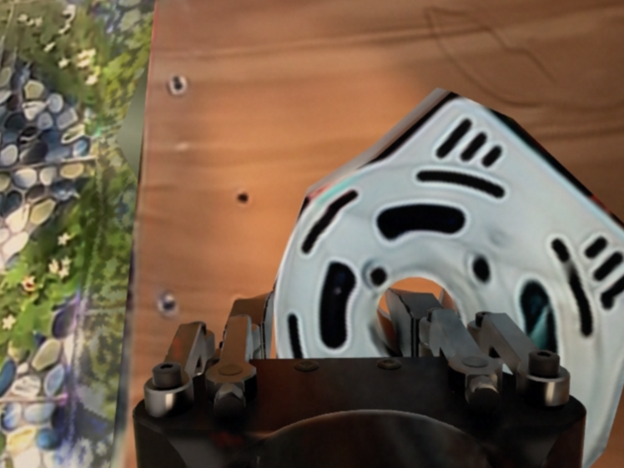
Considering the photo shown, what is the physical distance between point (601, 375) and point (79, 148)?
1023mm

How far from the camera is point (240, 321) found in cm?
15.5

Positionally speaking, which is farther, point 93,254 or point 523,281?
point 93,254

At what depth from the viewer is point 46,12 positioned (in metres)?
1.230

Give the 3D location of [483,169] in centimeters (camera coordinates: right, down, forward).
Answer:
(6.2, -2.3, 21.4)

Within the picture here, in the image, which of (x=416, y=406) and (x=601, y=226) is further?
(x=601, y=226)

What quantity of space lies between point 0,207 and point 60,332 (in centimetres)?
28.8

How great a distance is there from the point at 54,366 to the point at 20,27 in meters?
0.762

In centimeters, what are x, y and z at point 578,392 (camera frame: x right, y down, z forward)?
(8.7, 5.2, 19.6)

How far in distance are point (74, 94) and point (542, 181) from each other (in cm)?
108.0

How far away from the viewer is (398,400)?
124 mm

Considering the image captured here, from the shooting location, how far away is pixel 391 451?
0.082 m

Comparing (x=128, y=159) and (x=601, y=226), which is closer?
(x=601, y=226)

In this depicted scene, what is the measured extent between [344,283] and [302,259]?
21 millimetres

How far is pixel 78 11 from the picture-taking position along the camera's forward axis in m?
1.205

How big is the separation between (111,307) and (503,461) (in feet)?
2.923

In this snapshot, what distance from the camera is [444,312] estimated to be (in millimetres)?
158

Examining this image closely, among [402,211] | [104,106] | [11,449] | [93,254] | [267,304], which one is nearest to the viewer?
[267,304]

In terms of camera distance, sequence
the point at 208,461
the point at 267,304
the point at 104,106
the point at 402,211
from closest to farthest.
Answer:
1. the point at 208,461
2. the point at 267,304
3. the point at 402,211
4. the point at 104,106

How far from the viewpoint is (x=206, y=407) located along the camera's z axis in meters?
0.121

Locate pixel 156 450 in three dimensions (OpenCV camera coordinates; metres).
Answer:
(-0.030, 0.042, 0.113)

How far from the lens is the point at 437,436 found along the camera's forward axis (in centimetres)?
9.0

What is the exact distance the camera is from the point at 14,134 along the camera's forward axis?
1098 mm
